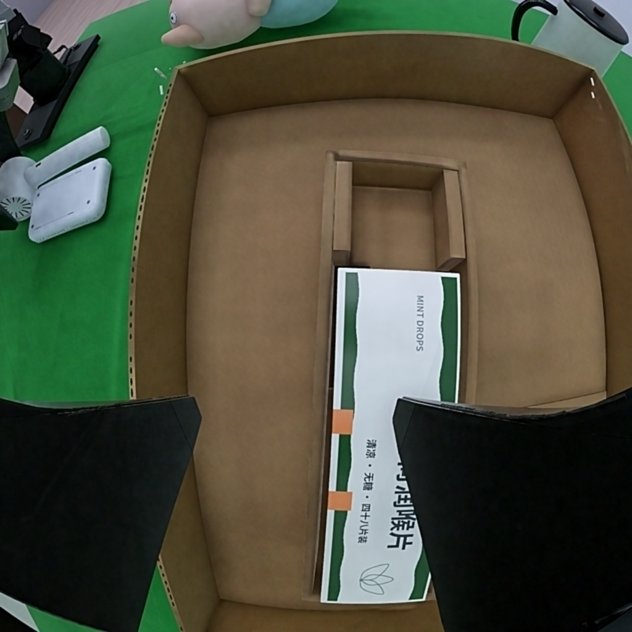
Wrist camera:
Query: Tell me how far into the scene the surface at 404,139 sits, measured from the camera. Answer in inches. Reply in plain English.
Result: About 8.8 inches from the camera.
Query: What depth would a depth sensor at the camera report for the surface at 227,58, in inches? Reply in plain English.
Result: Close to 6.6 inches.
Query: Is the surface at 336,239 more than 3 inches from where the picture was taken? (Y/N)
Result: Y
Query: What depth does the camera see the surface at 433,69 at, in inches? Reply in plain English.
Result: 7.4 inches.
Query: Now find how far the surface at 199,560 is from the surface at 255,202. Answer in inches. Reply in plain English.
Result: Around 10.6 inches.
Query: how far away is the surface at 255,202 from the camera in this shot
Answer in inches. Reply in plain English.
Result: Roughly 8.8 inches.
